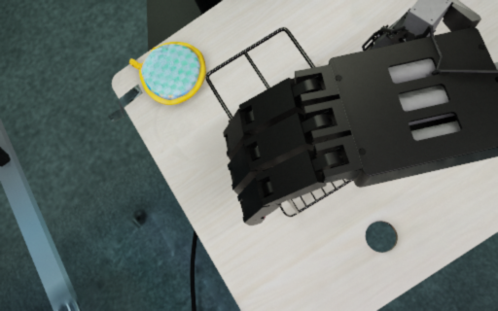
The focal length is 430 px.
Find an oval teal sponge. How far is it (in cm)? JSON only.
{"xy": [175, 69], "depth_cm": 76.4}
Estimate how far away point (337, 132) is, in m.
0.336
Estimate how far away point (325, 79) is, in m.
0.351
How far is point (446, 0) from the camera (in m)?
0.361
